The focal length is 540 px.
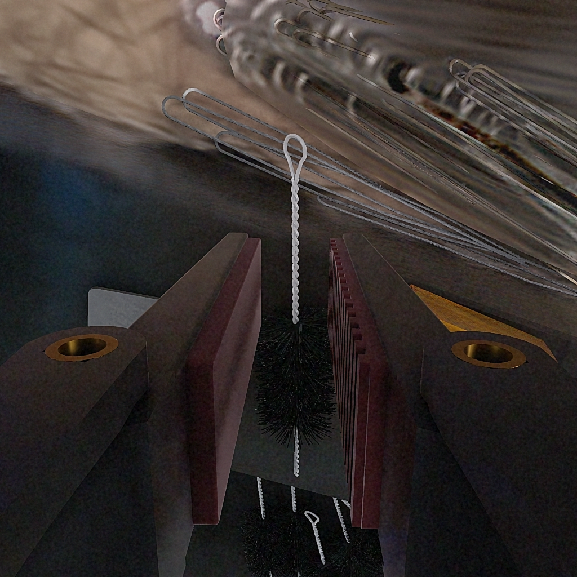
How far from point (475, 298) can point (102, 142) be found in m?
0.125

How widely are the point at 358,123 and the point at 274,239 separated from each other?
47mm

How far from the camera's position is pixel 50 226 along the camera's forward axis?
6.12 inches

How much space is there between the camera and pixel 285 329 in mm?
156

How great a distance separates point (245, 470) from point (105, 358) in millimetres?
175

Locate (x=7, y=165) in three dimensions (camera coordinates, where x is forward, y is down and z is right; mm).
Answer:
(146, -33, -76)

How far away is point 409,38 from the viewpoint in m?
0.147

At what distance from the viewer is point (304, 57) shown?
6.05 inches

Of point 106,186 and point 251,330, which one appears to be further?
point 106,186

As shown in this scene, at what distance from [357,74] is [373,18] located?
0.015 metres

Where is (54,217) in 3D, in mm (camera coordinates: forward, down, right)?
(154, -20, -67)

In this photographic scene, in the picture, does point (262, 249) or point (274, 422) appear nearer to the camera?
point (262, 249)

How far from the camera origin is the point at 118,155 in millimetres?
161

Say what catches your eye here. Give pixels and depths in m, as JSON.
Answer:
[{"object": "grey metal wires", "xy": [318, 173], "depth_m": 0.187}, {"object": "black twisted wire brush", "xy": [294, 354], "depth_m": 0.160}, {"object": "small bottle brush", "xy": [373, 538], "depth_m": 0.268}, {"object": "finished brush", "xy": [263, 560], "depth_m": 0.283}]

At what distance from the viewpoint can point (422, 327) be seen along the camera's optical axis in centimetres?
6.5

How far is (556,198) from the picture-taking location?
0.175 metres

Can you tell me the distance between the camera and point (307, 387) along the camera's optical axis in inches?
6.34

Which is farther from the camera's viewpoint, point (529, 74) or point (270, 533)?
point (270, 533)
